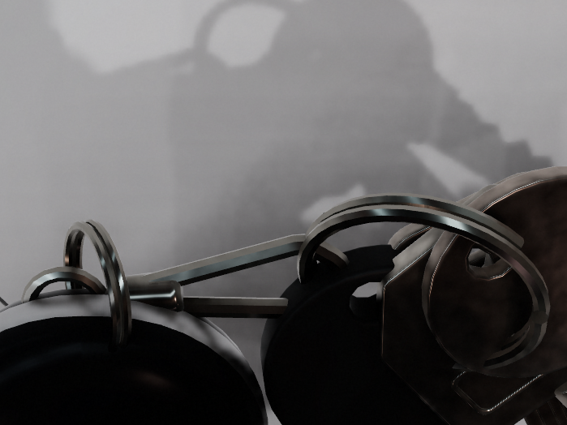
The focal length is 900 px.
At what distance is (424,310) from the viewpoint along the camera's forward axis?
0.09 m

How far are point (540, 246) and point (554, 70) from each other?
60 mm

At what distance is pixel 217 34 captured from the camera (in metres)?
0.13

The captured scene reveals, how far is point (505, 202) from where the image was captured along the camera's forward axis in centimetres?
8.4

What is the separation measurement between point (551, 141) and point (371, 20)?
36 millimetres

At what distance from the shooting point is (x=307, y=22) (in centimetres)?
13.3

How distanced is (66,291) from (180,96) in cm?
5.3

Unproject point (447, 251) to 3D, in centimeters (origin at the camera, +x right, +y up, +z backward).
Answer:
(1.5, -0.4, -8.5)

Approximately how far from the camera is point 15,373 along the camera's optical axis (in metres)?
0.09

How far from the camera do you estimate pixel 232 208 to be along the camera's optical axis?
145 mm

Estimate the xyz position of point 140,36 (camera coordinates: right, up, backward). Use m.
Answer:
(-0.021, 0.026, -0.132)

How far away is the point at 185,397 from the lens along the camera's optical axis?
8.7 cm

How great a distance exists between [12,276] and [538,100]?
0.292ft

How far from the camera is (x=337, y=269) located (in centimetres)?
9.1

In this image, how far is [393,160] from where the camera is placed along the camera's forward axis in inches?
5.65

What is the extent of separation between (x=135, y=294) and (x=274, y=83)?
0.06 m

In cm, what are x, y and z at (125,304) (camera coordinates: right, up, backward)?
(-1.5, -0.8, -8.2)
